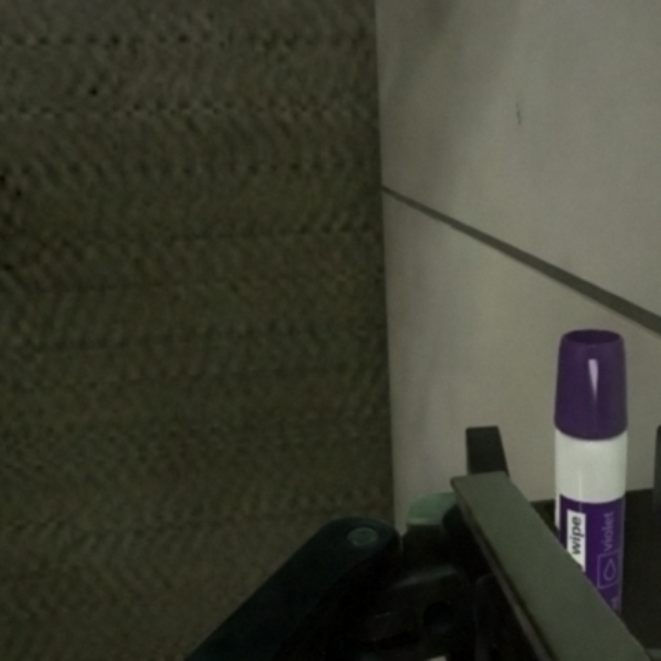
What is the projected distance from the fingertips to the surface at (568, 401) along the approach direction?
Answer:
1.9 cm along the approach axis.
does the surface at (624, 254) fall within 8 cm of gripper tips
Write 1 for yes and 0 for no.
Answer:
0
